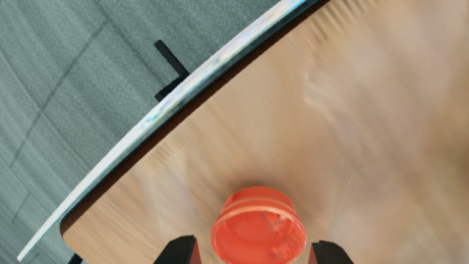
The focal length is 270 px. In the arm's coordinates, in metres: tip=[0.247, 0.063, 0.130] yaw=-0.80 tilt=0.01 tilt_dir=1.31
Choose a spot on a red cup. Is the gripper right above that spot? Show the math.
Red cup: at (250, 227)
Spot straight below the gripper: (255, 209)
Offset right in the picture ~ -0.003 m
Offset up in the picture ~ -0.013 m
Picture right, in the arm's axes = (cos(yaw), sin(yaw)) = (cos(-0.80), sin(-0.80)) = (0.697, -0.717)
Picture up, in the arm's axes = (-sin(yaw), cos(yaw)) = (0.717, 0.697)
Move = offset right * picture right + offset up * picture up = -0.003 * (0.697, -0.717) + (-0.013) * (0.717, 0.697) = (-0.011, -0.007) m
New position = tip + move = (0.247, 0.063) + (-0.011, -0.007) = (0.236, 0.056) m
Distance to move = sqrt((-0.011)**2 + (-0.007)**2) = 0.013 m
Lined up (within 0.02 m)? 0.013 < 0.02, so yes
